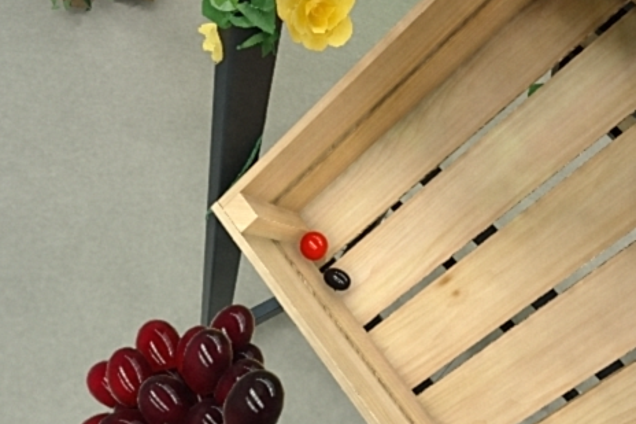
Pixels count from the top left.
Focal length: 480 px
**How wide must the gripper open to fit around the tomato seen at (310, 242)?**
2.8 cm.

